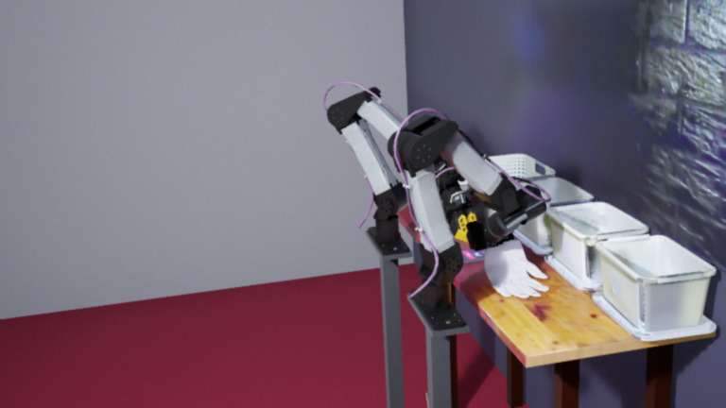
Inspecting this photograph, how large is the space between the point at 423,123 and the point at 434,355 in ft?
1.684

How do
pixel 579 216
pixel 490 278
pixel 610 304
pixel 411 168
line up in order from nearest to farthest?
pixel 411 168 → pixel 610 304 → pixel 490 278 → pixel 579 216

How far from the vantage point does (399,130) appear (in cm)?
172.1

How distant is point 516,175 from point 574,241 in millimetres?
685

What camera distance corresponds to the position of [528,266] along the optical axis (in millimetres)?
2082

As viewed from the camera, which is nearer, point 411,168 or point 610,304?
point 411,168

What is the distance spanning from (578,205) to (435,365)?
577mm

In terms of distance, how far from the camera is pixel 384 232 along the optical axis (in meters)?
2.303

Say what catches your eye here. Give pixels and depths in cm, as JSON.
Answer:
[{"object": "white glove", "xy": [507, 260], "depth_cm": 207.5}, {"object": "white container", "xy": [648, 282], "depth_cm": 172.2}, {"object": "white tray lid", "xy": [650, 336], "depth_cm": 175.8}]

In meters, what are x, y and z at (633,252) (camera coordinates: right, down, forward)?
(0.602, 0.108, 1.947)

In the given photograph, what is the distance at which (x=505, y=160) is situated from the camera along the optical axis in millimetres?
2683

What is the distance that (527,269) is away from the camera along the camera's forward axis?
2.080 m

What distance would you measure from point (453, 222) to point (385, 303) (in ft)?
1.194

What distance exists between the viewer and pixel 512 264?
207.7 centimetres

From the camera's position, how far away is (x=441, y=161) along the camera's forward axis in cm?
223.8

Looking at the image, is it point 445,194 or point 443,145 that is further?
point 445,194

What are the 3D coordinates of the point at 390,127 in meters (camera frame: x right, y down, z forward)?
(0.070, -0.194, 2.208)

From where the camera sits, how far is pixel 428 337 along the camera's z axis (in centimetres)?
192.2
